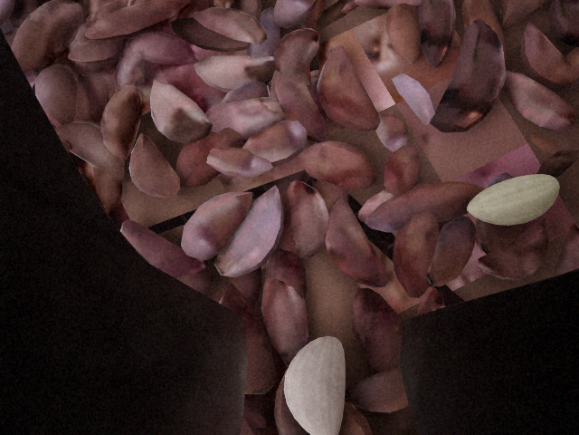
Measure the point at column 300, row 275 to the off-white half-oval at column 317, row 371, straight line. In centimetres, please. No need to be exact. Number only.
3
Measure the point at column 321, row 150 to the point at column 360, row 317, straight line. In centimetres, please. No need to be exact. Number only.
4
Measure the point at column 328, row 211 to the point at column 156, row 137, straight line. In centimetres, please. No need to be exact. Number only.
5
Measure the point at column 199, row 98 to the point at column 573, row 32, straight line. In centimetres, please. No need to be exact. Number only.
10
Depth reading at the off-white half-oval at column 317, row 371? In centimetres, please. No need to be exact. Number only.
12
